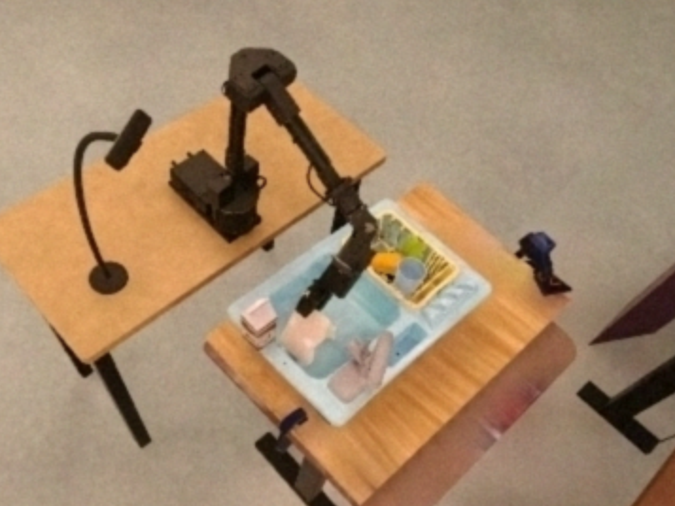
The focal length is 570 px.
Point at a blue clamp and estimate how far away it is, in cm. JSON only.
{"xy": [537, 244], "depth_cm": 106.8}
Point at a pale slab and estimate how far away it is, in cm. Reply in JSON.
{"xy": [307, 333], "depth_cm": 91.1}
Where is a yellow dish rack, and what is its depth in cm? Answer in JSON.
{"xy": [426, 293], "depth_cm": 100.6}
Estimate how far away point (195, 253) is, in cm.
111.3
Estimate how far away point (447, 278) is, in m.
0.988
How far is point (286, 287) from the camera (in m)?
0.978
